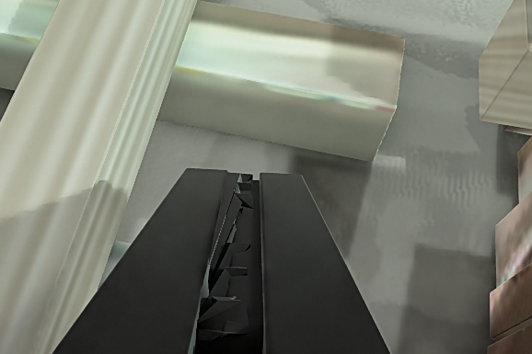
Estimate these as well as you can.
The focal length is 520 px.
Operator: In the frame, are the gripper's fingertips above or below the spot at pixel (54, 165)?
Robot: Below
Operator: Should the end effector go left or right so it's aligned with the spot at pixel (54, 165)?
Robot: Left
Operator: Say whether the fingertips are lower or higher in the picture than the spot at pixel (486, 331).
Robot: Higher
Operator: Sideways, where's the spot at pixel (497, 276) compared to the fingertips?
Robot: Right by 64 mm
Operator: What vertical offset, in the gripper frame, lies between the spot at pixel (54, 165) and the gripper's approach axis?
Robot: Up by 12 mm
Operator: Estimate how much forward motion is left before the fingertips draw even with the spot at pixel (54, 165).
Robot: 15 mm
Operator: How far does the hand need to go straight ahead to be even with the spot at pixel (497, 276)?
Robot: 45 mm
